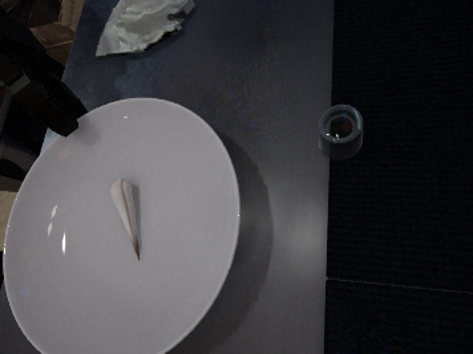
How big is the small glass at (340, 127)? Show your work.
Actual span ≈ 6.0 cm
Opposite edges: (340, 105), (340, 160)
Span in pixels = 160 − 105 = 55 px
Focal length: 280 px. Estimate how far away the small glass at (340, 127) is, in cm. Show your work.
Distance = focal length × actual span ÷ span in pixels = 280 × 6.0 ÷ 55 = 30.5 cm
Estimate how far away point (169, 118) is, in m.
0.353
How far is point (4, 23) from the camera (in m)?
0.327
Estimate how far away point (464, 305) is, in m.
0.258
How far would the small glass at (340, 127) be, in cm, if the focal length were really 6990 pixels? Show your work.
Distance = focal length × actual span ÷ span in pixels = 6990 × 6.0 ÷ 55 = 762.5 cm
